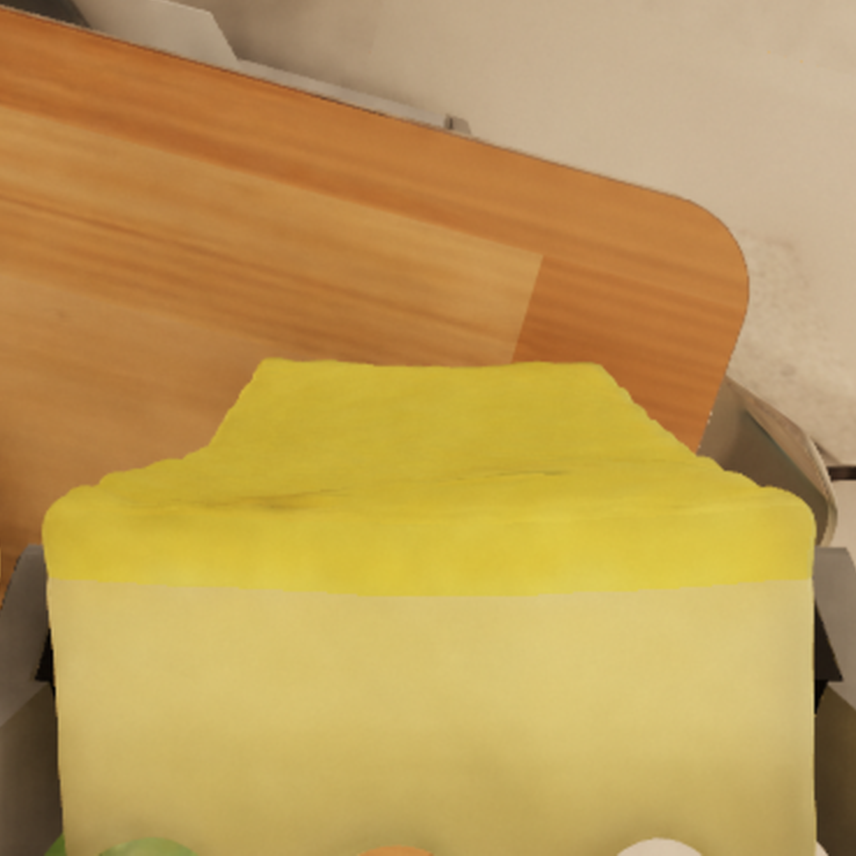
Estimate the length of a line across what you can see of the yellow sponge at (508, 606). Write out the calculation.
True size ≈ 5.6 cm
Edges: (48, 606), (813, 606)
Size in pixels = 813 - 48 = 765 px
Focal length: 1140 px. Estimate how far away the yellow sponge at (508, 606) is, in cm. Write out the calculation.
Depth = focal length · true size / size in pixels = 1140 · 5.6 / 765 = 8.3 cm
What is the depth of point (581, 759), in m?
0.09
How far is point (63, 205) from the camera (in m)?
0.21
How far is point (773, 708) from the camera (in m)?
0.08
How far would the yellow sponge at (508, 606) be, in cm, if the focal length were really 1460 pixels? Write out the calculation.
Depth = focal length · true size / size in pixels = 1460 · 5.6 / 765 = 10.7 cm
